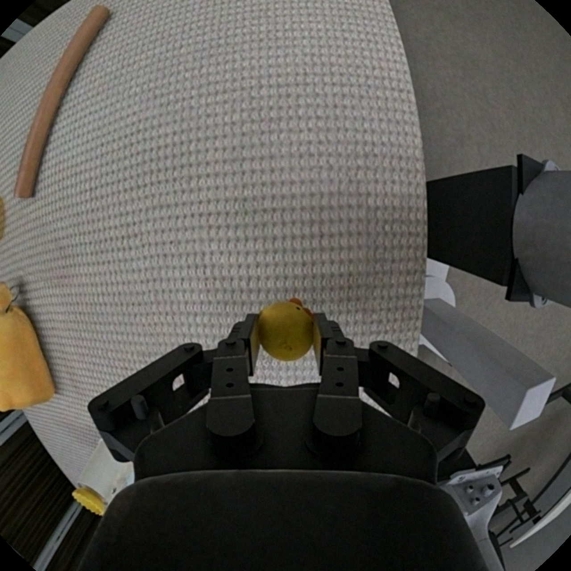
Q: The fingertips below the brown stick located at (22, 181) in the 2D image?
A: yes
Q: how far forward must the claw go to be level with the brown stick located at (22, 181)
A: 6.5 centimetres
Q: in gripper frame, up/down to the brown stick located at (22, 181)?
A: up: 14.1 centimetres
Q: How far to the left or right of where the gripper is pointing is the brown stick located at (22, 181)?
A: left: 31.8 centimetres
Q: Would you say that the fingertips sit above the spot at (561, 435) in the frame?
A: yes
